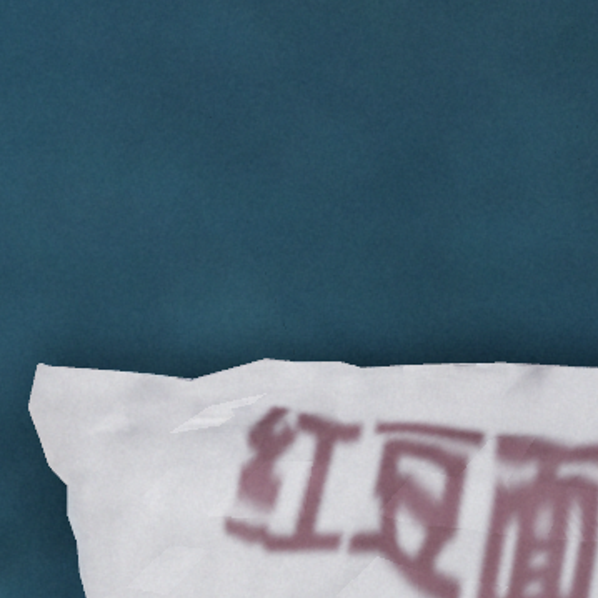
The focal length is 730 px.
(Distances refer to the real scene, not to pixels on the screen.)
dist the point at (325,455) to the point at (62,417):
0.024m
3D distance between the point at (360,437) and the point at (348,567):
0.012m
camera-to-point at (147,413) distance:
0.069m
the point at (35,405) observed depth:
0.069m
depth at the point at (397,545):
0.063m
